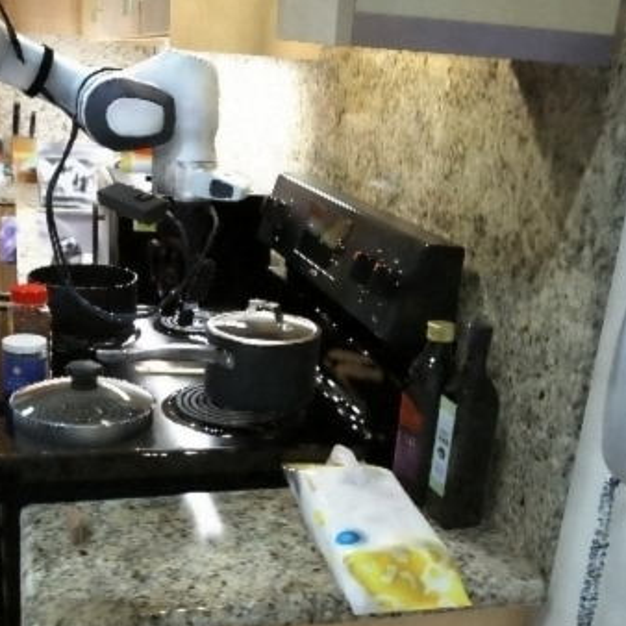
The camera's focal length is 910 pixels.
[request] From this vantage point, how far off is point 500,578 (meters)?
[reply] 1.075
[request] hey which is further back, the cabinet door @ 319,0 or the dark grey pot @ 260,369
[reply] dark grey pot
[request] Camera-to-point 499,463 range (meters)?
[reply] 1.192
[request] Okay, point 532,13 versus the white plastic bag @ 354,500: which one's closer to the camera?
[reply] point 532,13
